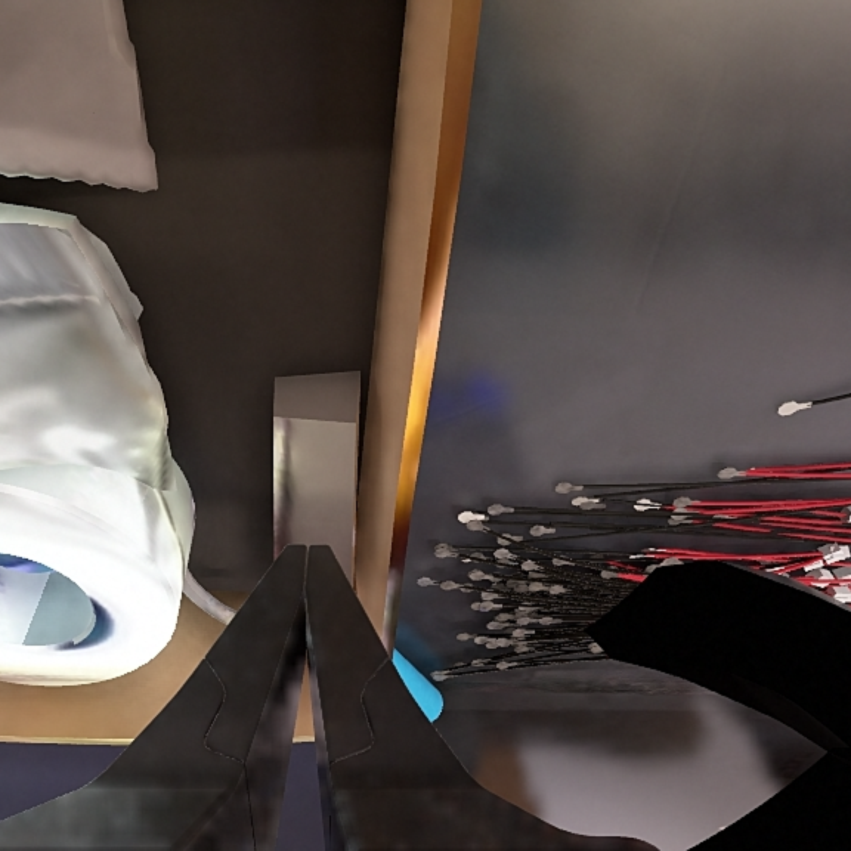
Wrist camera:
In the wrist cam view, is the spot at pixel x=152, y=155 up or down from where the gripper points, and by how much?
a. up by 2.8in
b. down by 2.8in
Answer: a
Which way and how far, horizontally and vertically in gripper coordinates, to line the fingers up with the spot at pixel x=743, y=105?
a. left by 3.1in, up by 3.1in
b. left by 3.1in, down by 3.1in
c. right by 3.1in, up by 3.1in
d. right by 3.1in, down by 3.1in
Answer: c
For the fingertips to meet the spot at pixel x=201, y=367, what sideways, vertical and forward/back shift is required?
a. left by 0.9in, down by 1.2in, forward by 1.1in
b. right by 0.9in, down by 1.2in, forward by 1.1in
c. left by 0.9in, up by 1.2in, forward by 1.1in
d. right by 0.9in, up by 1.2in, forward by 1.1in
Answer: c
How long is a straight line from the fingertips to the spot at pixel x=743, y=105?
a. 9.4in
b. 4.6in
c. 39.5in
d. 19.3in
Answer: b
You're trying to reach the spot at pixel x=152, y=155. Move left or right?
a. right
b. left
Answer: b
